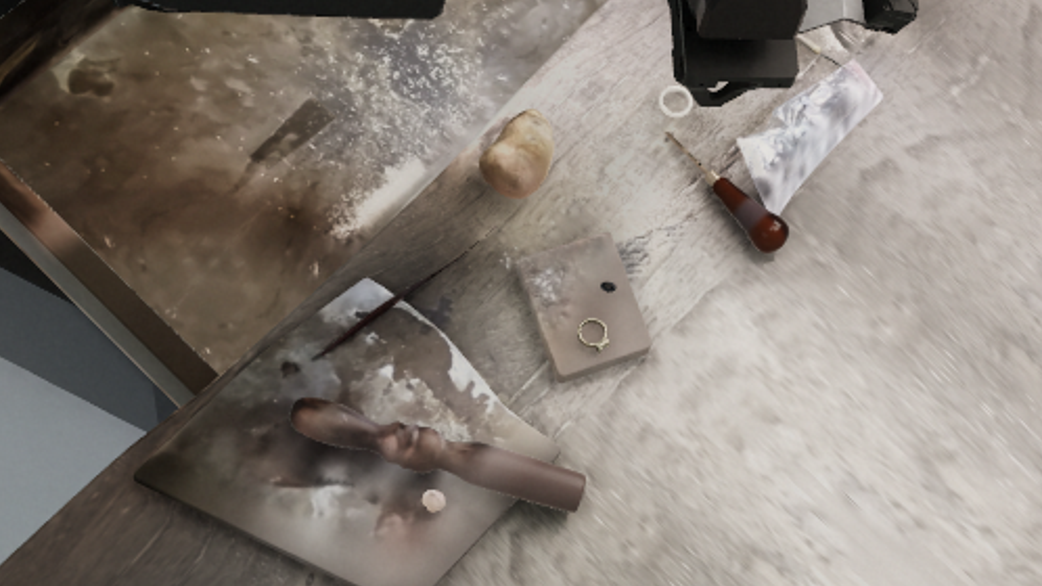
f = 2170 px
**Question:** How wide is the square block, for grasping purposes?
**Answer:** 0.06m.

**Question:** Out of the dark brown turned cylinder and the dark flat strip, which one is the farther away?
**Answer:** The dark flat strip.

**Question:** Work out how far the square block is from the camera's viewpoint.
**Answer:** 1.30m.

